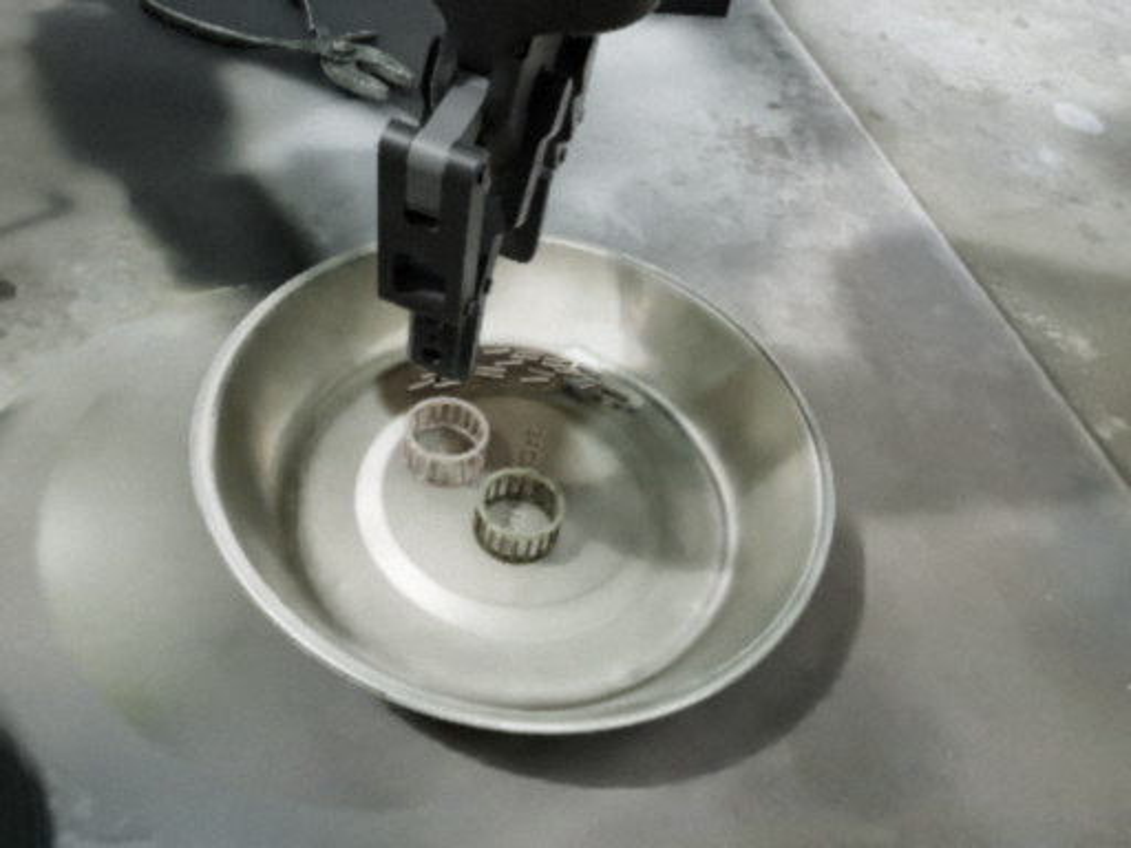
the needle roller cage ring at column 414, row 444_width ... 34mm.
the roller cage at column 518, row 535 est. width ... 31mm.
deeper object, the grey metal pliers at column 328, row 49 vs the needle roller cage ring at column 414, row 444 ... The grey metal pliers.
